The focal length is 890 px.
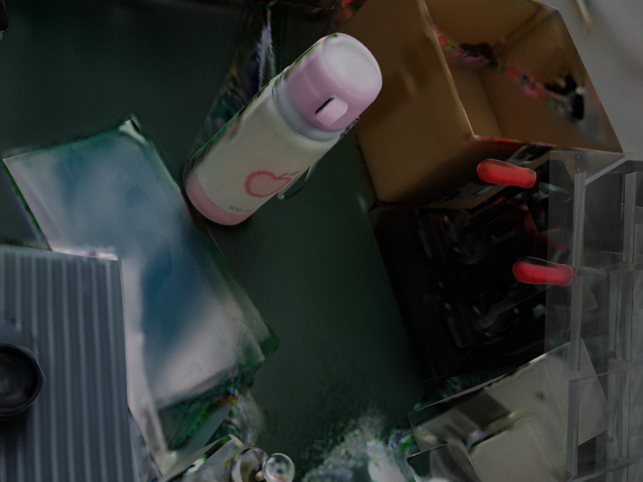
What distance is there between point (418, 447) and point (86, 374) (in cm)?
33.5

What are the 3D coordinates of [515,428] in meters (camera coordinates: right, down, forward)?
(0.161, 0.155, 0.740)

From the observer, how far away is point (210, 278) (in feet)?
2.553

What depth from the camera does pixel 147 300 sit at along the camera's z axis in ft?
2.389

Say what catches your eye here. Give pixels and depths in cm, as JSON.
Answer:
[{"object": "flat plastic bag", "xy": [109, 174], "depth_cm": 76.0}, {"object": "cream bottle", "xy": [281, 134], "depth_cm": 71.2}]

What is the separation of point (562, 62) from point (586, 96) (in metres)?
0.058

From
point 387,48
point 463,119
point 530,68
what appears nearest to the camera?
point 463,119

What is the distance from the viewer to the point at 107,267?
0.715 meters

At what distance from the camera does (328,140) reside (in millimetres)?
720

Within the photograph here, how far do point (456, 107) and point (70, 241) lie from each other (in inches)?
15.66

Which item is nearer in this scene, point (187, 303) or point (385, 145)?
point (187, 303)

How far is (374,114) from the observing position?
0.971 m

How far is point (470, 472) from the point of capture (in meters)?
0.801

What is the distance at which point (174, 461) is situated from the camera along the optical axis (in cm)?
68.0

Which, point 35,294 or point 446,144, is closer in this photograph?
point 35,294

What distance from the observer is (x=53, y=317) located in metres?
0.667

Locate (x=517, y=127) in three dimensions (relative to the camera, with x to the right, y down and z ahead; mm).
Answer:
(255, -148, 1159)

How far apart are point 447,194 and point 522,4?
27.0 centimetres
